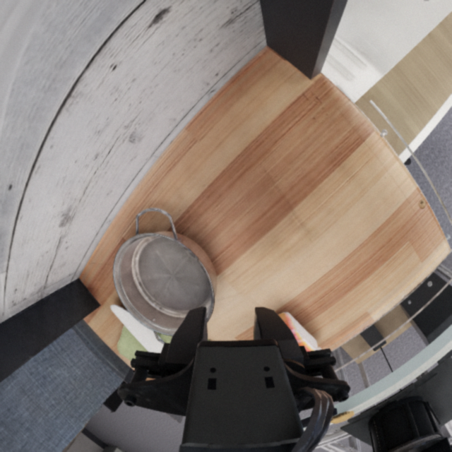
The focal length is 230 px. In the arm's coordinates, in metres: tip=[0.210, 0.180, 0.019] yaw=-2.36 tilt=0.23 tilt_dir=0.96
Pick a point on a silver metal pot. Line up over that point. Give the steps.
Silver metal pot: at (145, 287)
Going straight down, the gripper lands at: (246, 282)
Offset right in the image ≈ -0.102 m
Offset up in the image ≈ -0.018 m
Image right, in the arm's axes = (cos(yaw), sin(yaw)) = (cos(-2.36), sin(-2.36)) = (-0.710, -0.704)
Image up, in the arm's axes = (-sin(yaw), cos(yaw)) = (0.704, -0.710)
Move = offset right × image right + offset up × image up = -0.102 × (-0.710, -0.704) + (-0.018) × (0.704, -0.710) = (0.060, 0.085) m
New position = tip + move = (0.210, 0.180) + (0.060, 0.085) = (0.270, 0.265) m
Distance to move = √(0.060² + 0.085²) = 0.104 m
Lined up already (within 0.02 m)? 0.104 ≥ 0.02, so no
